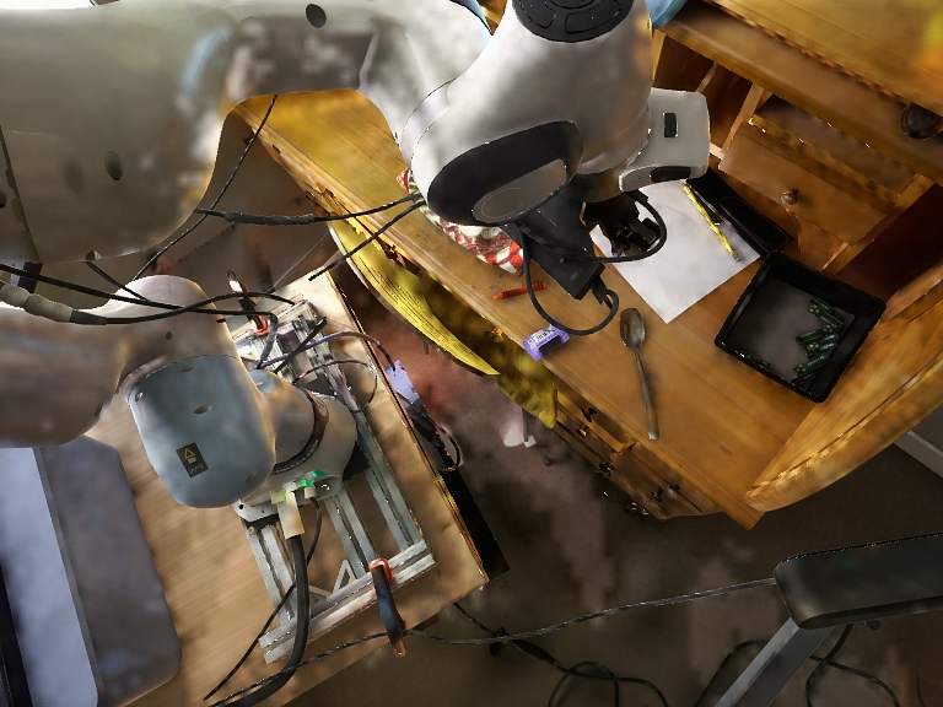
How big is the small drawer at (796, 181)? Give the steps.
Physical size ≈ 20.5 cm
Edges: (729, 144), (875, 225)
Size in pixels = √((875 − 729)² + (225 − 144)²) = 167 px
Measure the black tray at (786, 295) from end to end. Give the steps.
Physical size ≈ 17.2 cm
Edges: (767, 377), (828, 276)
Size in pixels = √((828 − 767)² + (377 − 276)²) = 118 px
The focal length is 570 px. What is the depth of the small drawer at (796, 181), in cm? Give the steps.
Distance from the camera = focal length × physical size ÷ size in pixels = 570 × 20.5 ÷ 167 = 70.0 cm
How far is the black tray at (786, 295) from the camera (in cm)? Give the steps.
Distance from the camera = focal length × physical size ÷ size in pixels = 570 × 17.2 ÷ 118 = 83.1 cm
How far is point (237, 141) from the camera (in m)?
1.37
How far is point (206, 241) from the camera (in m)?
1.50
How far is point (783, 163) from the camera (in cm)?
72.8
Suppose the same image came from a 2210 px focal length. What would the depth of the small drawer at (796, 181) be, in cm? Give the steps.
Distance from the camera = focal length × physical size ÷ size in pixels = 2210 × 20.5 ÷ 167 = 271.3 cm
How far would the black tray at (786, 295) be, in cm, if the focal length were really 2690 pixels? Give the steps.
Distance from the camera = focal length × physical size ÷ size in pixels = 2690 × 17.2 ÷ 118 = 392.1 cm
